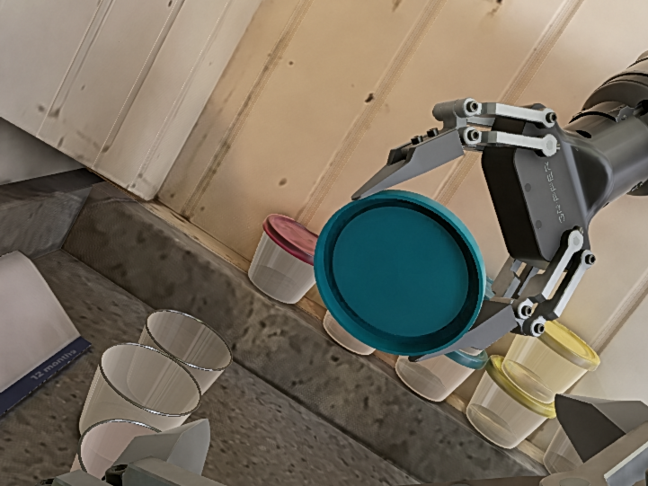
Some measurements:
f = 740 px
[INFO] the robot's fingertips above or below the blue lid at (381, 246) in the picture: Below.
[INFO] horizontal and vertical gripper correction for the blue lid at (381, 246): Right: 7 millimeters; up: 40 millimeters.
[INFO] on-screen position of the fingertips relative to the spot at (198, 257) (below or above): Below.
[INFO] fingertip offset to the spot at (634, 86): Right: 149 millimeters; up: 123 millimeters; forward: 182 millimeters.
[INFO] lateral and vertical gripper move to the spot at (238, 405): Left: 100 millimeters; down: 124 millimeters.
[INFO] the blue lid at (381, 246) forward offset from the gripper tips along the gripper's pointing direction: 114 millimeters.
